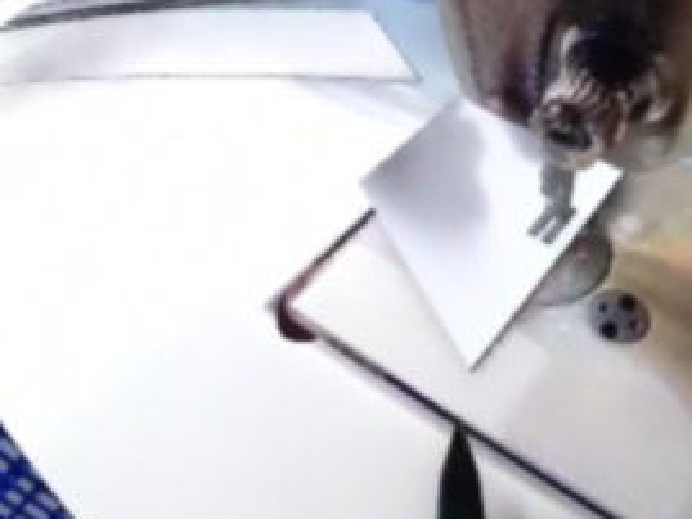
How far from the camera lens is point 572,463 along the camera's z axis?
196mm

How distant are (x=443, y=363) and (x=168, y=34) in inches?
12.37

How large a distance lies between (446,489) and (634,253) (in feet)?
0.45

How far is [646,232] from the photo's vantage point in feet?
0.84

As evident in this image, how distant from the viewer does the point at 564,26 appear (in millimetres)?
140

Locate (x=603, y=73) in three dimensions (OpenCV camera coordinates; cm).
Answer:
(5.3, -4.1, 12.6)

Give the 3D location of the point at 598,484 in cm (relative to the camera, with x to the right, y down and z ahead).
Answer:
(8.1, 7.3, 18.9)

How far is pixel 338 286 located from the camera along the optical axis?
25.8cm

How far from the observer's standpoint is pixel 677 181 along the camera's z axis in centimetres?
27.3

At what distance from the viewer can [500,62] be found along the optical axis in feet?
0.55

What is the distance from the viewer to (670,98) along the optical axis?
129 millimetres

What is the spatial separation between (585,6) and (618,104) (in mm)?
27

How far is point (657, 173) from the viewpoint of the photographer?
0.28 meters

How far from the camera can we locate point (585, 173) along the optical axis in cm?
28.0

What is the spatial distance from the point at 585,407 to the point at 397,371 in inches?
2.68

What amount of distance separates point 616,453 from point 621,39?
0.14 m

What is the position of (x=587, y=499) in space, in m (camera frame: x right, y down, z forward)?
(0.076, 0.077, 0.187)
